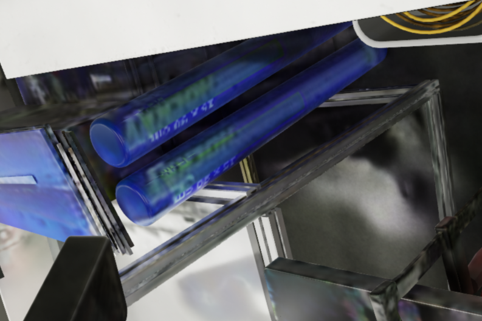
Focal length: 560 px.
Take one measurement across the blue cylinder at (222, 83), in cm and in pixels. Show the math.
Actual size: about 8.9 cm
Opposite edges: (209, 59), (231, 100)
Size in the image = sqrt((231 - 209)^2 + (100 - 59)^2) = 47 px
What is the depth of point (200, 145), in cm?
104.0
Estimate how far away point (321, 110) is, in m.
1.799
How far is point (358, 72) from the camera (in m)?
1.450
